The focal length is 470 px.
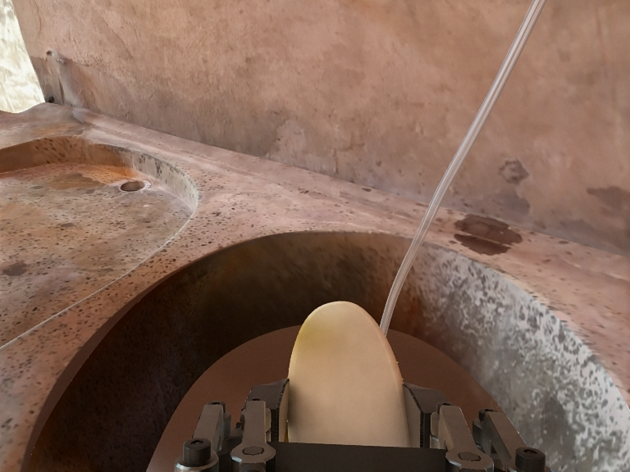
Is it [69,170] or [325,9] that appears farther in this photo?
[69,170]

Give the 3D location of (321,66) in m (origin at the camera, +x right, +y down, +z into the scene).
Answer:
(0.008, -0.202, 0.566)

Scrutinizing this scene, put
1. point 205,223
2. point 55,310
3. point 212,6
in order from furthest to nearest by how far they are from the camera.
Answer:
point 212,6 → point 205,223 → point 55,310

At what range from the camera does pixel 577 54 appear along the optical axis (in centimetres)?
41.7

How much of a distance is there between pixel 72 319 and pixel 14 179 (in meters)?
0.454

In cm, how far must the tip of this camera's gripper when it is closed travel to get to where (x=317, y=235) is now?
33.3

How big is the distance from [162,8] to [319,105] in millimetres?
277

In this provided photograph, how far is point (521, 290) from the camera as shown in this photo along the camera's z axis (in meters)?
0.454

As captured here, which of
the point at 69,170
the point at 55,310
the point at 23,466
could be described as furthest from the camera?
the point at 69,170

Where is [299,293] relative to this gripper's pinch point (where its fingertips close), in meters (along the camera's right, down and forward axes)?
(-0.031, -0.002, 0.341)

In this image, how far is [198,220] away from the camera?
22.62 inches

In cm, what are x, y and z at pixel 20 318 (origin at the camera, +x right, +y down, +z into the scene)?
(-28.1, 7.9, 45.2)

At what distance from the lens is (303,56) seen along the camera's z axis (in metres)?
0.573

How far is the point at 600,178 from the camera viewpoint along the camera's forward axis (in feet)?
1.488

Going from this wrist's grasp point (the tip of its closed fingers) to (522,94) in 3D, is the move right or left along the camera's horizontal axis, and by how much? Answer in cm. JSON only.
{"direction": "right", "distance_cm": 18.6}

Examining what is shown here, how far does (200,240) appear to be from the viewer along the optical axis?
0.536 m

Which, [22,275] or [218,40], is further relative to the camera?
[218,40]

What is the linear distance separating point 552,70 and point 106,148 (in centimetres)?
67.8

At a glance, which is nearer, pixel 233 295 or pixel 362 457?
pixel 362 457

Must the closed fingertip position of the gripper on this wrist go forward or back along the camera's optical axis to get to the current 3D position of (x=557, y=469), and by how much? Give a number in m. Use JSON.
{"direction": "forward", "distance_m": 0.169}

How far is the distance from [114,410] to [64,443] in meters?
0.057

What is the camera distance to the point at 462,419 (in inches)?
5.39

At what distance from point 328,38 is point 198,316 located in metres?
0.345

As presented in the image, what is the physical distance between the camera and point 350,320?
0.233 meters

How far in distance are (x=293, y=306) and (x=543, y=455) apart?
1.536ft

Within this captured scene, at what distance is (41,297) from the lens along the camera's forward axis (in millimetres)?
484

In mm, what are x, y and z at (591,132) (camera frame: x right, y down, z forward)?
(256, -96, 439)
